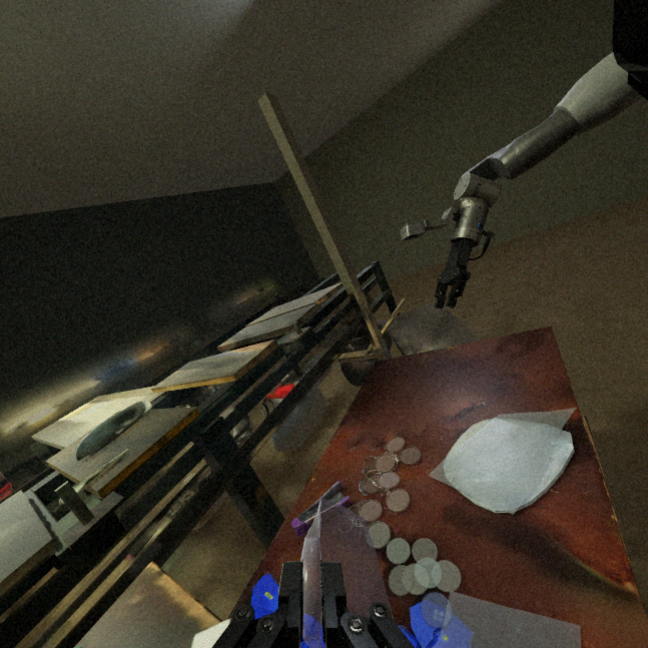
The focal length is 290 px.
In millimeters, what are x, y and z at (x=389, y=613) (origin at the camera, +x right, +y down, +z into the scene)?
(22, 100, 100)

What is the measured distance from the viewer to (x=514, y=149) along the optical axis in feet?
1.948

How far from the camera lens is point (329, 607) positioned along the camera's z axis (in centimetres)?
10.2

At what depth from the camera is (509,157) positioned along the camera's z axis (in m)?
0.598

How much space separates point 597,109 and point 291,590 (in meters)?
0.799

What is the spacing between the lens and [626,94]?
1.685 ft

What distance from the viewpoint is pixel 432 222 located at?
632mm

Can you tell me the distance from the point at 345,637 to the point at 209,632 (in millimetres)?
266

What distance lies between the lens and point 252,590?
467mm

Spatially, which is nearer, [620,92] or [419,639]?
[419,639]

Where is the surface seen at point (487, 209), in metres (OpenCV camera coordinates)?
(0.344, -0.247, 0.634)

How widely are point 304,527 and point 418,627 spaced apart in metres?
0.232

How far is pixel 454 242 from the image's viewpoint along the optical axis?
66.9cm

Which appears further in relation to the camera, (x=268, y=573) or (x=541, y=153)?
(x=541, y=153)

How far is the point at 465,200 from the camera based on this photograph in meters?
0.642

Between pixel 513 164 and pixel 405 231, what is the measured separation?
9.35 inches

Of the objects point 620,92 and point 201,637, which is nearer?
point 201,637
